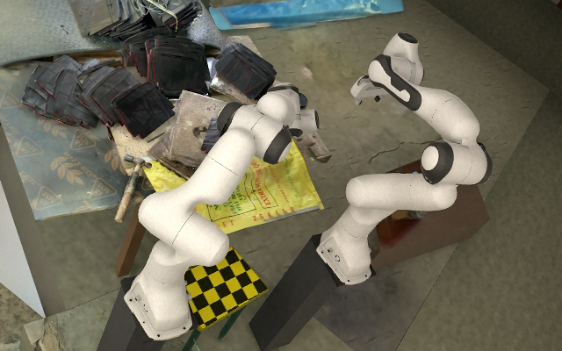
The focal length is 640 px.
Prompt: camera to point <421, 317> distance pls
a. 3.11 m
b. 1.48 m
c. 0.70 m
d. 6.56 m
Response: a

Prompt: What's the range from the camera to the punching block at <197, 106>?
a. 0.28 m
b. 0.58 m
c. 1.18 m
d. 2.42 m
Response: d

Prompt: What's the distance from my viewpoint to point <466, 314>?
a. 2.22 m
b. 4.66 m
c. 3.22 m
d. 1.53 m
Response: c

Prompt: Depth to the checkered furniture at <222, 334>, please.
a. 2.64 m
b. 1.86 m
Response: a

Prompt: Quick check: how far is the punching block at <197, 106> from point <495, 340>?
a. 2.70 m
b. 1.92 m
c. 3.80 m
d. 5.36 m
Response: b

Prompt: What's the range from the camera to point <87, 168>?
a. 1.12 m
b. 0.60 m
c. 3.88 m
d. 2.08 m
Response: d

